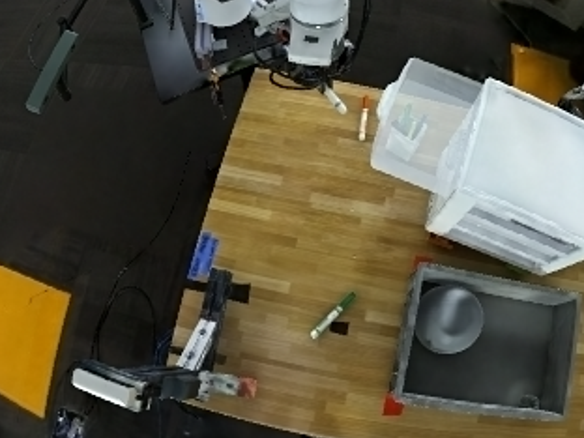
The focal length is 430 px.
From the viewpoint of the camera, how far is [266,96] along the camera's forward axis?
44.29 inches

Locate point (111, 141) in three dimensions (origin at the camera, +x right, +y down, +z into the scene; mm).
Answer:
(-916, -385, 1999)

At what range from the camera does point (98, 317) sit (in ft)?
5.71

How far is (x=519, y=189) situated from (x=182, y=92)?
0.90 m

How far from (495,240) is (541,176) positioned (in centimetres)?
17.8

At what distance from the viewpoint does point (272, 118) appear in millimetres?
1102

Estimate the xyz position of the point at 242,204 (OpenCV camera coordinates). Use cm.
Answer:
(-12.1, -3.4, 103.6)

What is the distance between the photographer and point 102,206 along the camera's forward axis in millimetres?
1895

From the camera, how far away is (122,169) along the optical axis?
1.95 m

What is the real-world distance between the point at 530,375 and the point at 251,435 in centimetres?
112.8

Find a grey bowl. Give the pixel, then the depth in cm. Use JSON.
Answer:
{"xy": [455, 332], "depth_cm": 80.8}

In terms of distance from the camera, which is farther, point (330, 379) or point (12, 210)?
point (12, 210)

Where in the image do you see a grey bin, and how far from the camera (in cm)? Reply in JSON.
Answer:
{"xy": [526, 322], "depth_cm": 88.9}

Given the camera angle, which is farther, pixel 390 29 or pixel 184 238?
pixel 390 29

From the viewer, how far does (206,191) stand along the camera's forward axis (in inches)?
73.88

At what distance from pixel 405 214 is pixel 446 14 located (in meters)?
1.71

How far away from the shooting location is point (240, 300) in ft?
3.17

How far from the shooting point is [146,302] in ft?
5.73
